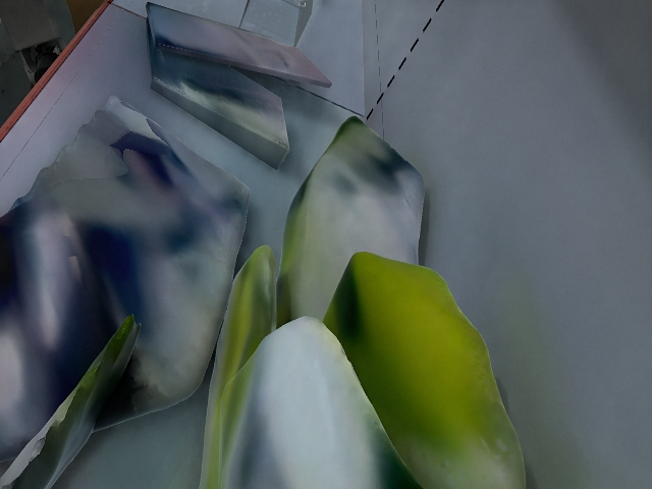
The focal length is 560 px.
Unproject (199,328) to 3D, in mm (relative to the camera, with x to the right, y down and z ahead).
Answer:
(-78, 52, 347)

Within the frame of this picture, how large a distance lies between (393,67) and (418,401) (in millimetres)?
462

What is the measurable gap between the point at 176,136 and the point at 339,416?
33.6 cm

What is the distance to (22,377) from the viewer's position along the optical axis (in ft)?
0.957

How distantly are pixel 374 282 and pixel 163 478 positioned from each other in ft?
0.520

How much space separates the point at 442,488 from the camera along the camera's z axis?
8.76 inches

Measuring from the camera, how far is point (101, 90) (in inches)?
19.00

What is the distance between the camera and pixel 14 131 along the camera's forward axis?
412 millimetres

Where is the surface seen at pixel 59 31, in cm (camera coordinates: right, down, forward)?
(-47.5, -38.0, 100.3)

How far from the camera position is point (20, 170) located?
39.3cm

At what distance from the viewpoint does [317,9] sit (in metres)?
0.787

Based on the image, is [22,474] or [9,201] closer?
[22,474]

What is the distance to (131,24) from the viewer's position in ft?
1.849

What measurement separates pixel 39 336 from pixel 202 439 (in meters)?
0.109

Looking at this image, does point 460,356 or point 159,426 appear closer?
point 460,356

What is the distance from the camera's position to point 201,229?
403mm

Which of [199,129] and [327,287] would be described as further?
[199,129]

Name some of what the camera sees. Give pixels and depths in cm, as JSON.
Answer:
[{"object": "thin flat box", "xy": [186, 33], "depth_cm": 55.6}, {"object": "thin pointed packet", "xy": [47, 455], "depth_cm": 23.5}]
